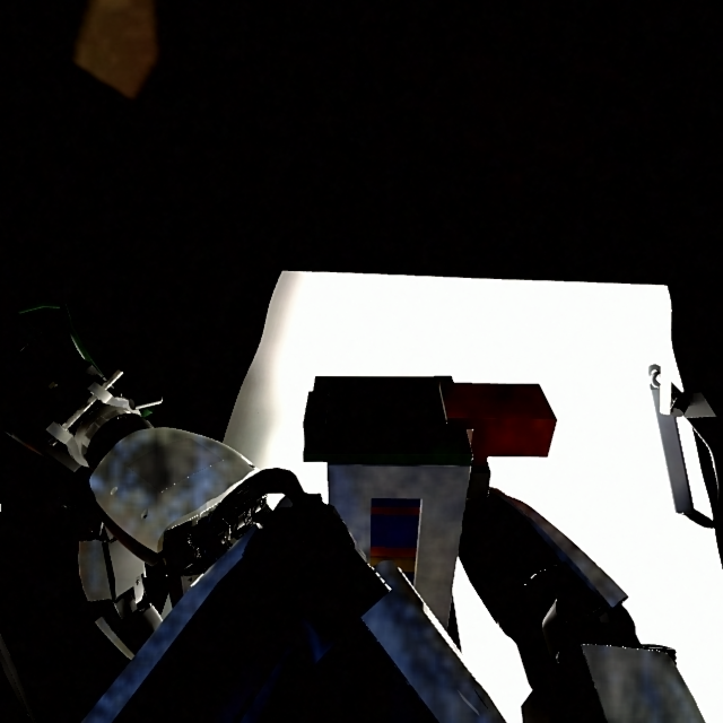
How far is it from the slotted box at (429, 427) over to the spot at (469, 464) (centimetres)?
1.5 centimetres.
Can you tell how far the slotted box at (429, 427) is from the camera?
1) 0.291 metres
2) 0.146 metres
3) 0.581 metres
2
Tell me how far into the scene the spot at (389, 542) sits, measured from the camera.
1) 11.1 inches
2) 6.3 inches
2
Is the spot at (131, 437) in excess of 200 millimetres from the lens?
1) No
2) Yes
2
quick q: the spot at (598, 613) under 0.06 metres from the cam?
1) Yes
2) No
2
